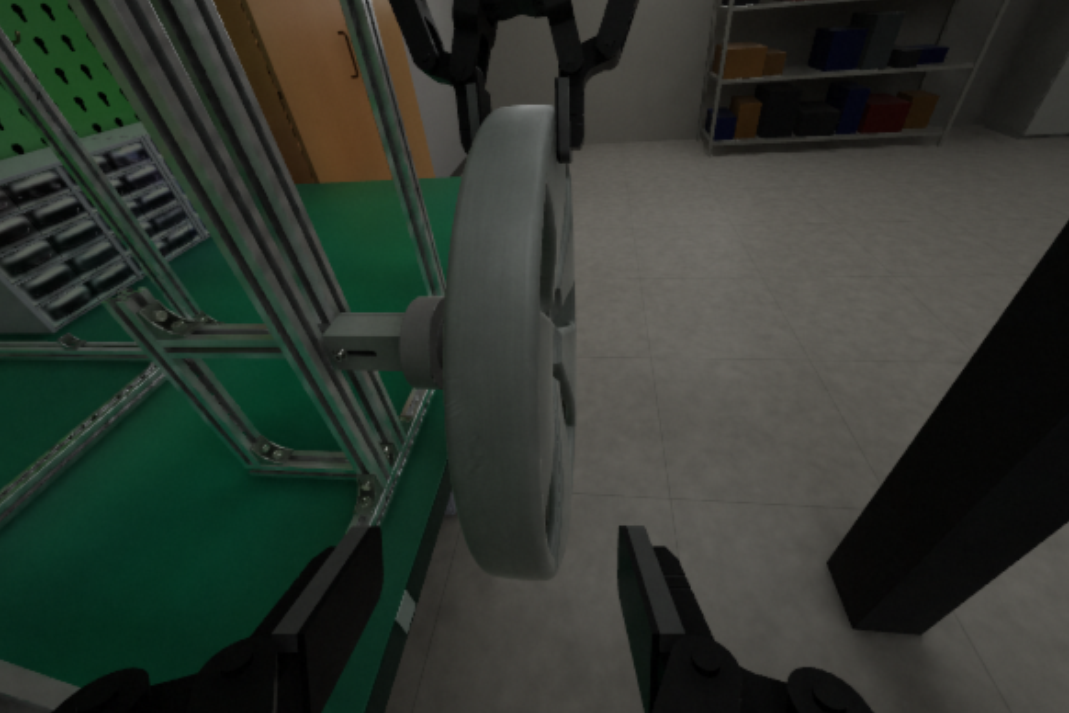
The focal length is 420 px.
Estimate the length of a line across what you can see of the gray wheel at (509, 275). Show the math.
Real span ≈ 21.6 cm
Edges: (509, 107), (509, 578)
Apparent span = 578 − 107 = 471 px
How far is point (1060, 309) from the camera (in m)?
0.52
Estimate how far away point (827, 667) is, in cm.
90.4
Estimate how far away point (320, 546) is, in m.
0.37
